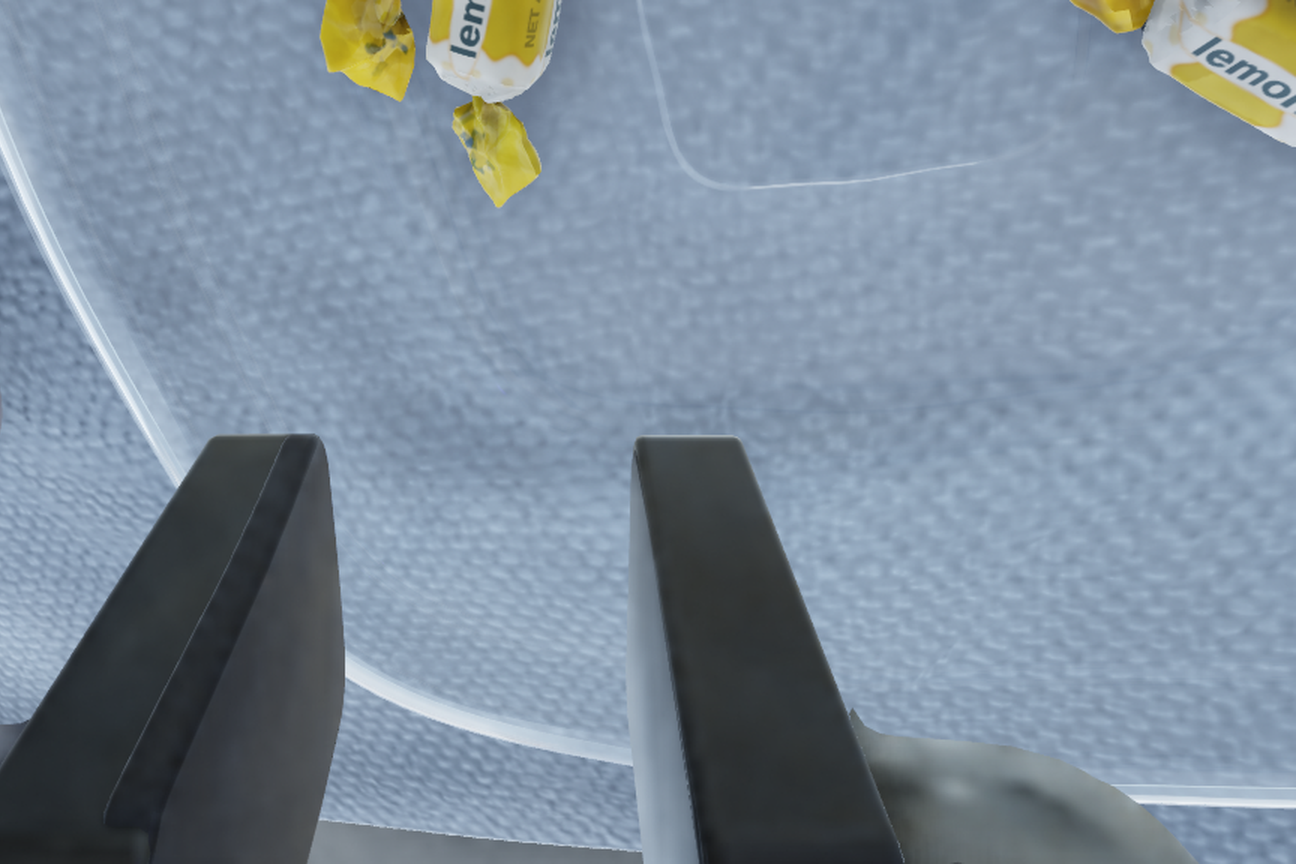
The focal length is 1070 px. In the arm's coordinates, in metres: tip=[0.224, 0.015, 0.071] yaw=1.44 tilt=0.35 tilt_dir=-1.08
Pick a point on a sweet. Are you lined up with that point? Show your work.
Sweet: at (386, 56)
Where the gripper would land: (691, 125)
Gap right in the picture ≈ -0.040 m
Gap up in the picture ≈ 0.008 m
Picture right, in the arm's axes = (cos(yaw), sin(yaw)) = (cos(1.44), sin(1.44)) = (0.130, 0.991)
Picture up, in the arm's axes = (-sin(yaw), cos(yaw)) = (-0.991, 0.130)
Move = gap right × picture right + gap up × picture up = -0.040 × (0.130, 0.991) + 0.008 × (-0.991, 0.130) = (-0.013, -0.039) m
Target = tip + move = (0.224, 0.015) + (-0.013, -0.039) = (0.211, -0.024) m
Length of the move = √((-0.013)² + (-0.039)²) = 0.041 m
Lined up (within 0.02 m)? 0.041 ≥ 0.02, so no
